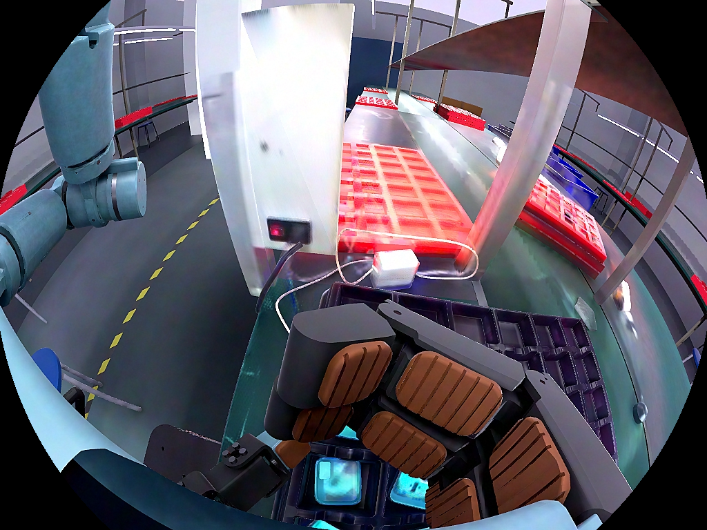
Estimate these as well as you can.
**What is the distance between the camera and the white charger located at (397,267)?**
Close to 315 mm.

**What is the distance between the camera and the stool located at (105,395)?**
Close to 502 mm.

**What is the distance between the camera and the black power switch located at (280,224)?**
Close to 256 mm.

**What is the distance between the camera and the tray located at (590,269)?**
Close to 429 mm.

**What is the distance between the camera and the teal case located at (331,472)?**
Close to 157 mm.

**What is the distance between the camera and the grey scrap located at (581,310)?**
Close to 341 mm.

